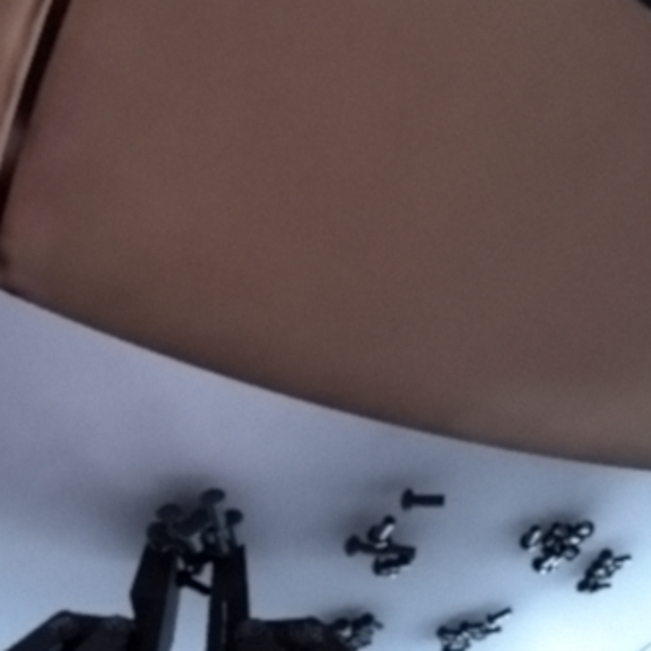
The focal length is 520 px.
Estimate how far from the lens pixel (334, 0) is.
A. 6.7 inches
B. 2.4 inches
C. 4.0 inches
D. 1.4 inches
B

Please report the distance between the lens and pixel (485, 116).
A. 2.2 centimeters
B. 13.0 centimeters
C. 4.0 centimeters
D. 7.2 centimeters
D

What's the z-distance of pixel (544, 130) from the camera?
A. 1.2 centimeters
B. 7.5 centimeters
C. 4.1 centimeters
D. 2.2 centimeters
B

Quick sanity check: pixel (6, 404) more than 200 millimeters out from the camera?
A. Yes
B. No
B

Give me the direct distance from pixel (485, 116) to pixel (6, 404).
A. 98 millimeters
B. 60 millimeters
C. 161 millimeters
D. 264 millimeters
A

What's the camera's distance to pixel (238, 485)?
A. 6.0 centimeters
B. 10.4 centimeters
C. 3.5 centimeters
B

